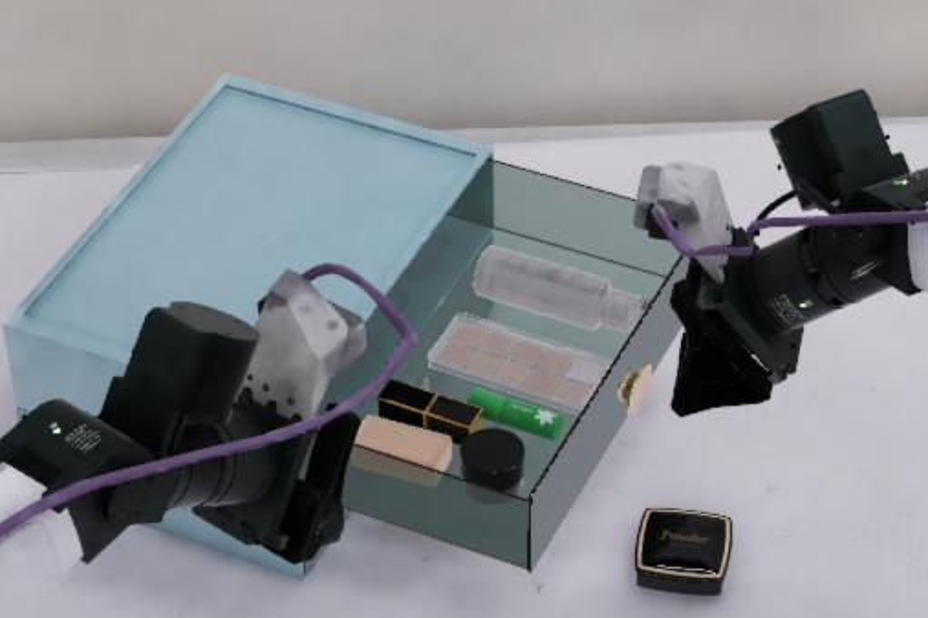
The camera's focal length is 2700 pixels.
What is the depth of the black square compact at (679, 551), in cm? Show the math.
Actual size: about 6.7 cm
Edges: (635, 546), (730, 557)
Size in pixels = sqrt((730 - 635)^2 + (557 - 546)^2) = 96 px
Distance from the camera = focal length * actual size / size in pixels = 2700 * 6.7 / 96 = 188.4 cm
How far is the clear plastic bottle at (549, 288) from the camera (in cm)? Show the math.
Actual size: about 10.0 cm
Edges: (475, 266), (601, 305)
Size in pixels = sqrt((601 - 475)^2 + (305 - 266)^2) = 132 px
Distance from the camera = focal length * actual size / size in pixels = 2700 * 10.0 / 132 = 204.5 cm
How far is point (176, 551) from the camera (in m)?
1.961
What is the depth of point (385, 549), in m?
1.956
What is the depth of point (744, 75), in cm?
231.2
